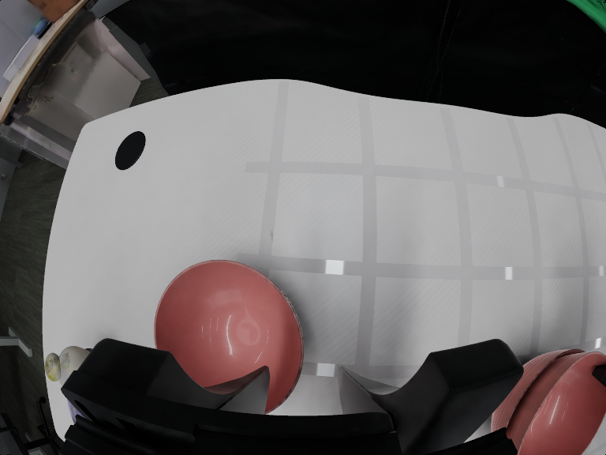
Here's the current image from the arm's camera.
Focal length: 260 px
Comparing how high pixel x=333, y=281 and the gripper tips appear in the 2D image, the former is higher.
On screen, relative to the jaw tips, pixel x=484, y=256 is higher.
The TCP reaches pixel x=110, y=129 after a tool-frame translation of 30.7cm left, 15.9cm up and 25.1cm forward.
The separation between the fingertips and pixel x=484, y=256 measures 18.3cm.
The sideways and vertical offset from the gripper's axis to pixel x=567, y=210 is 29.7cm right and 8.1cm up.
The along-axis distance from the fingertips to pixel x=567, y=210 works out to 8.2cm.
